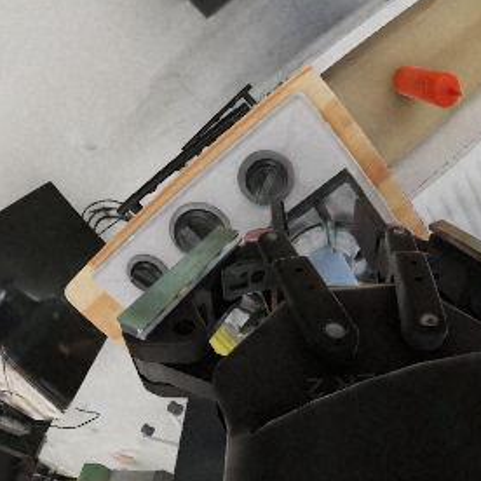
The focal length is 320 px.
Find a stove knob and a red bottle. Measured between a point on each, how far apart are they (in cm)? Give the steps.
Stove knob: at (267, 187), depth ≈ 25.1 cm
Red bottle: at (427, 79), depth ≈ 24.5 cm
Offset across the image ≈ 17.9 cm
Depth offset = 25.1 − 24.5 = 0.6 cm
Total distance = √(offset across the image² + depth offset²) = √(17.9² + 0.6²) = 17.9 cm
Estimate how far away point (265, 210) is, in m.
0.28
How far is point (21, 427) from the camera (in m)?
0.60
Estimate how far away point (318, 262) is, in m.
0.26
